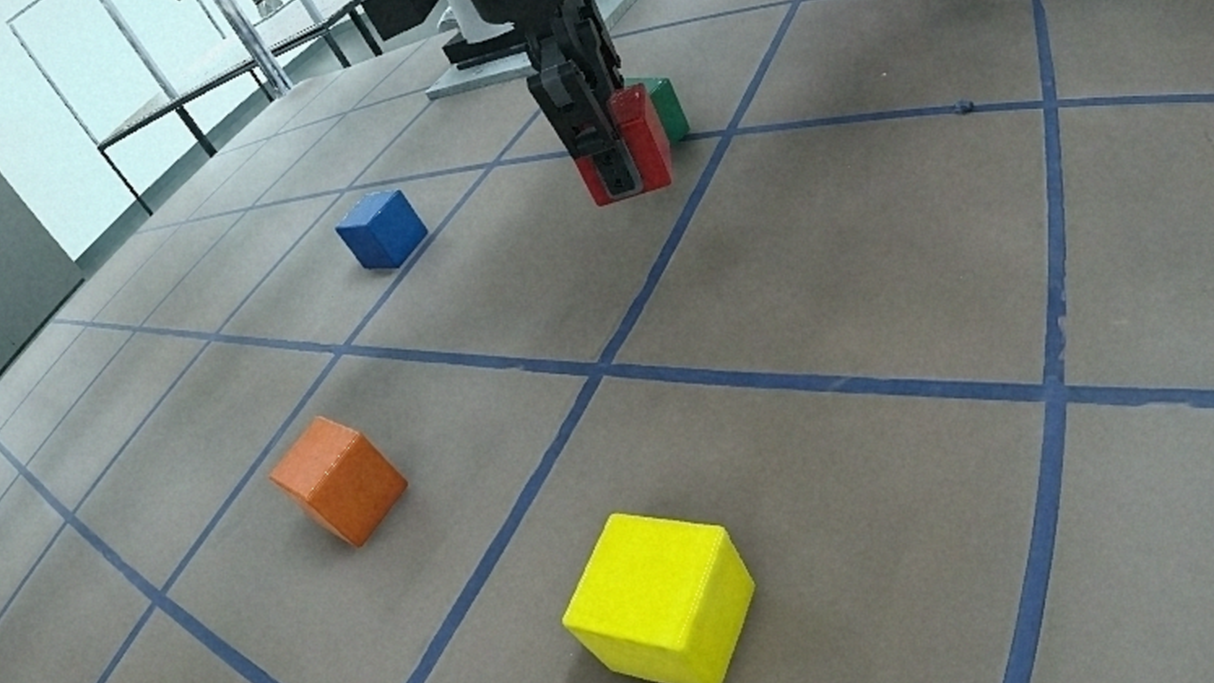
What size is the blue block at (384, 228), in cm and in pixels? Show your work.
Actual size ≈ 6.8 cm
Edge pixels: (356, 257), (409, 204)
Apparent size = sqrt((409 - 356)^2 + (257 - 204)^2) = 75 px
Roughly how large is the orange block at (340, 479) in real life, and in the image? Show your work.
Actual size ≈ 6.7 cm
Edge pixels: (295, 442), (385, 515)
Apparent size = sqrt((385 - 295)^2 + (515 - 442)^2) = 116 px
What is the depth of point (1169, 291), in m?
0.267
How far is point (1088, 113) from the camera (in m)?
0.375
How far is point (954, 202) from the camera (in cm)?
38.2
